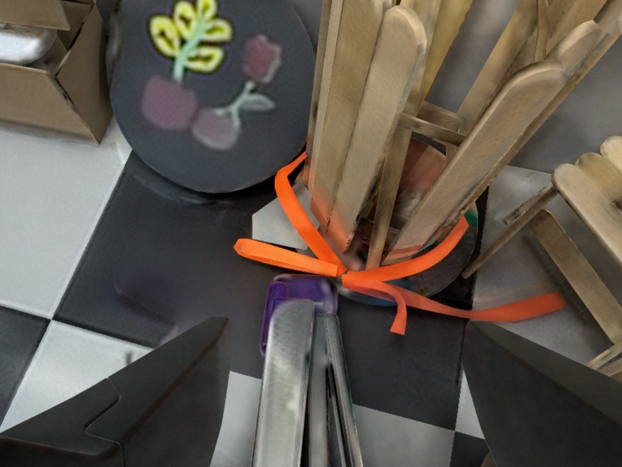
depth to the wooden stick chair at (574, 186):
14.8 cm.
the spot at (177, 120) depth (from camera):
19.3 cm.
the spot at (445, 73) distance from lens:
19.4 cm.
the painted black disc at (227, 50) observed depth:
18.6 cm.
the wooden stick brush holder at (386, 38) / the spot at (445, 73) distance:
10.8 cm.
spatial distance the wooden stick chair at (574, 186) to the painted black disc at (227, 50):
12.1 cm.
